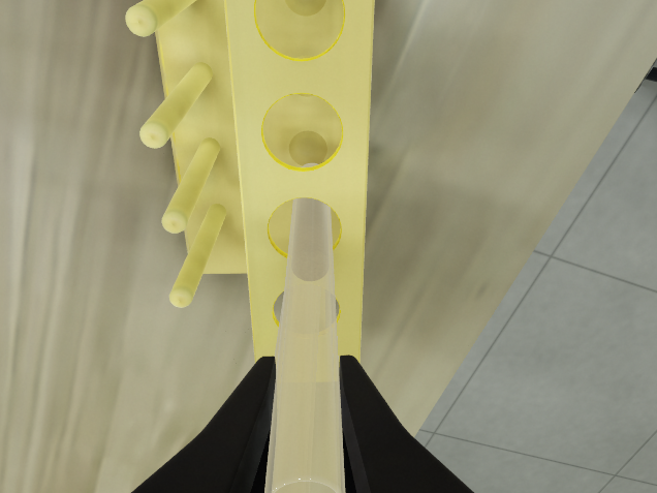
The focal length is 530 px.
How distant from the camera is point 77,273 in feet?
0.901

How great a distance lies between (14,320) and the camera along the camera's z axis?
28.9 centimetres

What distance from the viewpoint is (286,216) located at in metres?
0.248

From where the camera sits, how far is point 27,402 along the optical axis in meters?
0.320

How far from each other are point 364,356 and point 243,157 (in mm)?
185

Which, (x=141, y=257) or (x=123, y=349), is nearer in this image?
(x=141, y=257)

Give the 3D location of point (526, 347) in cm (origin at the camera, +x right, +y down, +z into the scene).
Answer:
(48.9, 24.9, 129.4)

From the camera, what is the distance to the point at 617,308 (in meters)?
1.237

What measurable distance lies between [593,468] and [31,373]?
1.657m

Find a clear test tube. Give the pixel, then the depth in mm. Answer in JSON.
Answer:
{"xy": [312, 464], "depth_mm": 88}

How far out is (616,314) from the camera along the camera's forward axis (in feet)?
4.090

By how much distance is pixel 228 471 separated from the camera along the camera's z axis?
6.8cm

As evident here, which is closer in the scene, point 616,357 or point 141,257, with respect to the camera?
point 141,257

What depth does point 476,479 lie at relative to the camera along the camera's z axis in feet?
5.084

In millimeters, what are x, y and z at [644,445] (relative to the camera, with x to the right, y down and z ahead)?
(903, 569, 1495)

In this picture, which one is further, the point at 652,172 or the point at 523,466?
the point at 523,466

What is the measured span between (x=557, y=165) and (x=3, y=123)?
0.253m

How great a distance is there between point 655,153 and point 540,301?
15.80 inches
